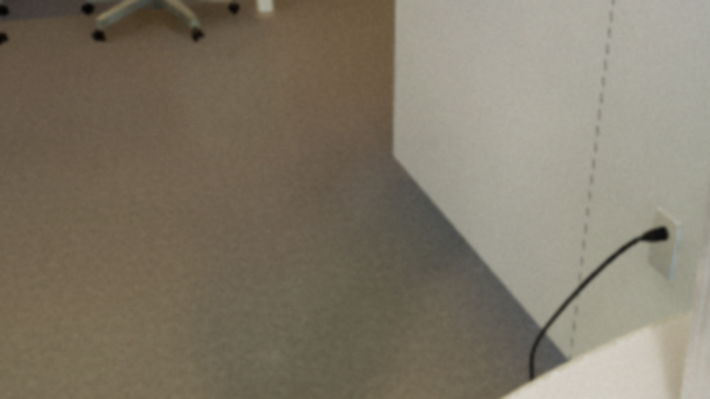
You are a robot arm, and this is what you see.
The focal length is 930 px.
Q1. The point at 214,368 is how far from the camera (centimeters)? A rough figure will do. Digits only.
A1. 206

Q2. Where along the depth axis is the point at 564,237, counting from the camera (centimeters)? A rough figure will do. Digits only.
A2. 198

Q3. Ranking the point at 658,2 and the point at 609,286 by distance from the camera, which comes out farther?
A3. point at 609,286

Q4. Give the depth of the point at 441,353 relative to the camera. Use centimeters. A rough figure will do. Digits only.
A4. 209

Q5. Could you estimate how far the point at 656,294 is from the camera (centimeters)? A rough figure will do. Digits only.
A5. 168

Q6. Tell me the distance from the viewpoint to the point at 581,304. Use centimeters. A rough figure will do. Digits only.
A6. 195

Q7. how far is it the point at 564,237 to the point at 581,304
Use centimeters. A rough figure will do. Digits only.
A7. 15

